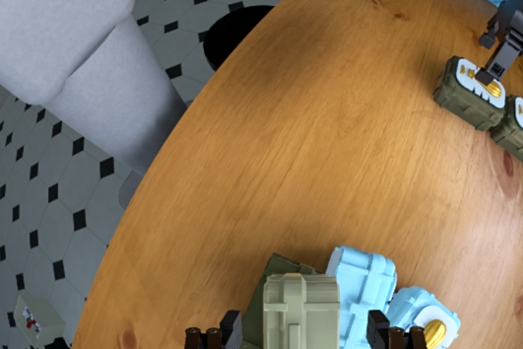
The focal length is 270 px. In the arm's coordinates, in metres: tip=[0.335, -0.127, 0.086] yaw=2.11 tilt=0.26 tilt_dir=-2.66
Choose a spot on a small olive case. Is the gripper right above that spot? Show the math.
Small olive case: at (520, 128)
Spot straight below the gripper: (304, 325)
Error right in the picture ≈ 0.289 m
Error up in the picture ≈ 0.188 m
Picture right, in the arm's axes = (cos(yaw), sin(yaw)) = (cos(2.11), sin(2.11)) = (-0.513, 0.858)
Picture up, in the arm's axes = (-sin(yaw), cos(yaw)) = (-0.858, -0.513)
Move = error right × picture right + error up × picture up = 0.289 × (-0.513, 0.858) + 0.188 × (-0.858, -0.513) = (-0.310, 0.152) m
Goal = tip + move = (0.335, -0.127) + (-0.310, 0.152) = (0.025, 0.025) m
Distance to move = √((-0.310)² + 0.152²) = 0.345 m
Lined up (within 0.02 m)? 0.345 ≥ 0.02, so no
